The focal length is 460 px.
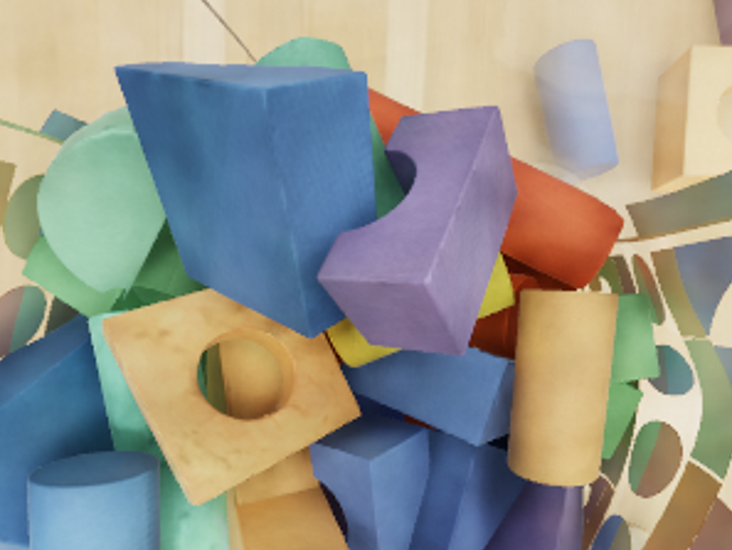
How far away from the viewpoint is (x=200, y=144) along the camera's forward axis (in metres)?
0.154

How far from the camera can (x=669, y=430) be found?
0.587 ft

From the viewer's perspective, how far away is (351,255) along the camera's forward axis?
5.65 inches

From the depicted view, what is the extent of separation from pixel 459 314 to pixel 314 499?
10.9 cm

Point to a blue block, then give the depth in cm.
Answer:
(267,188), 13.9 cm

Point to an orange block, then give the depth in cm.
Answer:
(181, 415), 17.0 cm

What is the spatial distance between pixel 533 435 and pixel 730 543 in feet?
0.248

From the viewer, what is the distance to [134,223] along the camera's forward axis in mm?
195

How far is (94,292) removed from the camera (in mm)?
207

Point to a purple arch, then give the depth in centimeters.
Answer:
(415, 260), 13.0 centimeters

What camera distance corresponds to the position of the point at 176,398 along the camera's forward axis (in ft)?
0.565

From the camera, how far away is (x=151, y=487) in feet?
0.536

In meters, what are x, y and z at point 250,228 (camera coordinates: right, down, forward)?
(-0.033, -0.010, 0.154)

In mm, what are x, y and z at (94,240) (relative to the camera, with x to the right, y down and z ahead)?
(-99, -7, 195)

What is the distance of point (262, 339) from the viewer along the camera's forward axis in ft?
0.668
